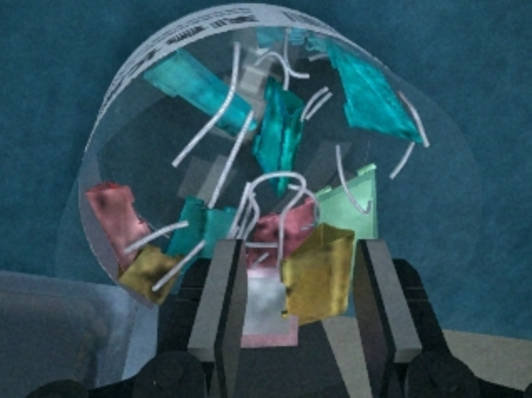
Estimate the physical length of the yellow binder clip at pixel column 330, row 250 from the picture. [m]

0.033 m.

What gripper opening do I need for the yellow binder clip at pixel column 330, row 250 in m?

0.022 m.

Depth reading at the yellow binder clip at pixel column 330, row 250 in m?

0.124 m.

